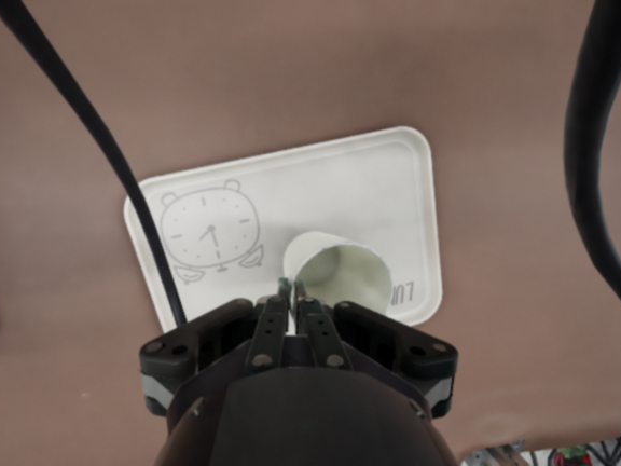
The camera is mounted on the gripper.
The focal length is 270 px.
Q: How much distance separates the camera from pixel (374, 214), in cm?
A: About 30.6cm
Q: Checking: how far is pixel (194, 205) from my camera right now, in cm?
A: About 25.4cm
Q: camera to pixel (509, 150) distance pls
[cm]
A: About 33.9cm
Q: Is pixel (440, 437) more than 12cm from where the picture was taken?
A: No
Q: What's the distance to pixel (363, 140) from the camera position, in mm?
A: About 283mm
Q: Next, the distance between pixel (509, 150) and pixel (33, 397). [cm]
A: About 57.7cm
